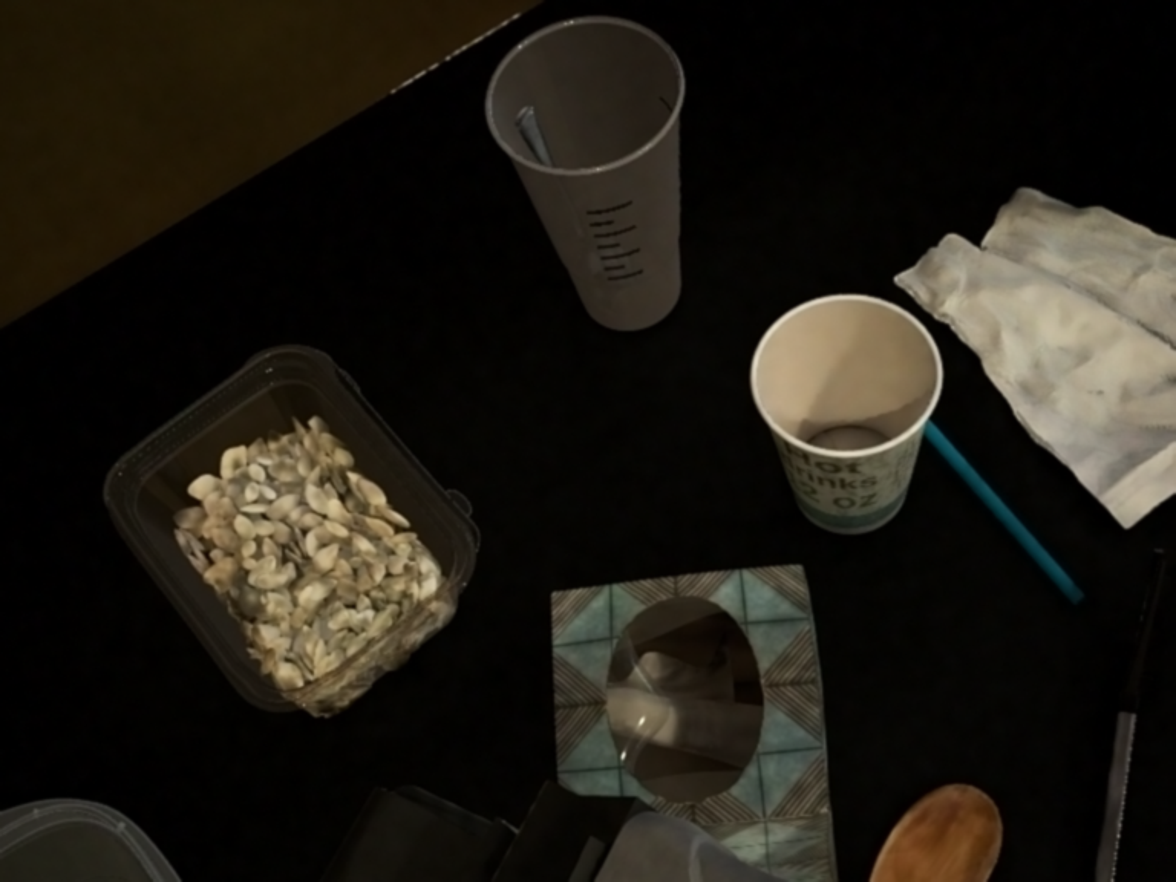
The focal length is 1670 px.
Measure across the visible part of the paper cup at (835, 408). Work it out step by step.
Real size: about 8.5 cm
Opposite edges: (750, 379), (921, 437)
Size in pixels = sqrt((921 - 750)^2 + (437 - 379)^2) = 181 px
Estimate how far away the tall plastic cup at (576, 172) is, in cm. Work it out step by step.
Real size: about 8.3 cm
Opposite edges: (517, 171), (678, 174)
Size in pixels = sqrt((678 - 517)^2 + (174 - 171)^2) = 161 px
Depth = focal length * real size / size in pixels = 1670 * 8.3 / 161 = 86.1 cm
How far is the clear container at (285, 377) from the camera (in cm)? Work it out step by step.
Real size: about 17.9 cm
Opposite edges: (200, 397), (398, 656)
Size in pixels = sqrt((398 - 200)^2 + (656 - 397)^2) = 326 px
Depth = focal length * real size / size in pixels = 1670 * 17.9 / 326 = 91.7 cm
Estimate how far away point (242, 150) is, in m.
1.036
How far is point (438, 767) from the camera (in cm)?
84.4
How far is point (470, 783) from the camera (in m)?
0.838
